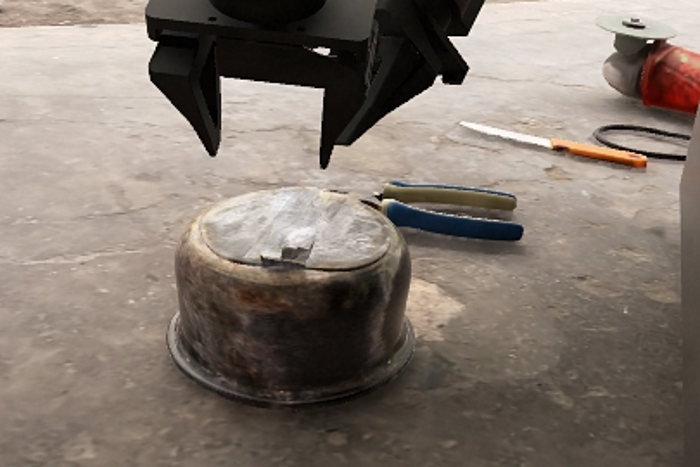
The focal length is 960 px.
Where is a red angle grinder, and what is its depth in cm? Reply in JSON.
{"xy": [664, 75], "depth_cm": 114.9}
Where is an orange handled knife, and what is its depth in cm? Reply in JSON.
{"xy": [566, 147], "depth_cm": 101.4}
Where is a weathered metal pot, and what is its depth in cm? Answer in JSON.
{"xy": [242, 332], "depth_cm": 56.7}
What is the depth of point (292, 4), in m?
0.429
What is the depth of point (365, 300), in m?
0.572
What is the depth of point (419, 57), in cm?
64.0
